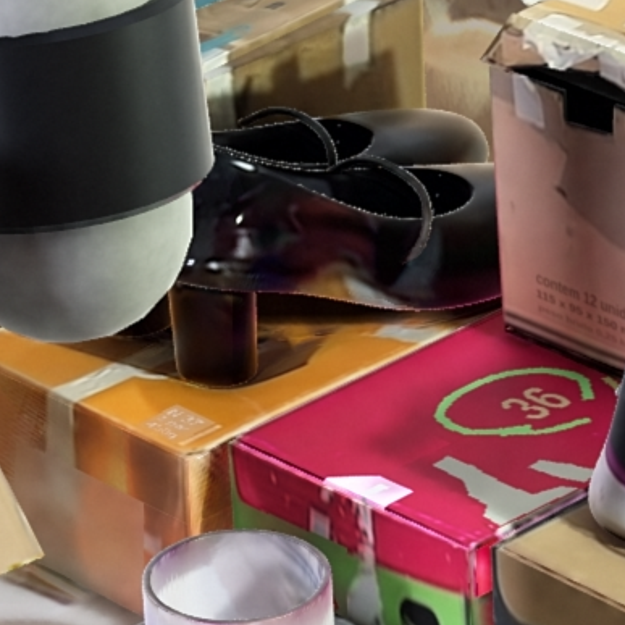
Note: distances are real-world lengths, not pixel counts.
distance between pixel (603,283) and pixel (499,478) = 0.11 meters
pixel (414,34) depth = 2.31 meters
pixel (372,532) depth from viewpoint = 1.98 meters
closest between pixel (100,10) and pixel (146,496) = pixel (100,10)
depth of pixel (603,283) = 2.05 meters
